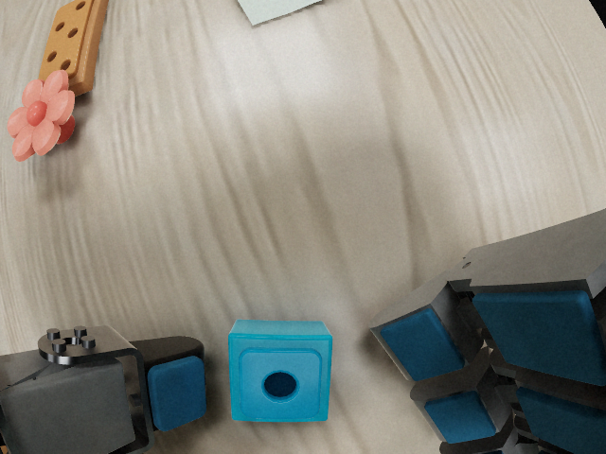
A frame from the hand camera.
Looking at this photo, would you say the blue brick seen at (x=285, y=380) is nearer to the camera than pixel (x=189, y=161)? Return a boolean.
true
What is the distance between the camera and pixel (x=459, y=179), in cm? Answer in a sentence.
From the viewpoint of this photo, pixel (x=459, y=179) is 11 cm away.
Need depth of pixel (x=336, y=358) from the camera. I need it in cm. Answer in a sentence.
In camera coordinates, pixel (x=336, y=358) has a depth of 10 cm.
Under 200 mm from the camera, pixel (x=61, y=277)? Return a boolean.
true
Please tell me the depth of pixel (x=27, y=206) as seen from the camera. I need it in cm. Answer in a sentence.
From the lens, pixel (x=27, y=206) is about 10 cm away.
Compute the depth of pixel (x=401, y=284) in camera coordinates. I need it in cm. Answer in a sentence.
Pixel (x=401, y=284) sits 11 cm from the camera.
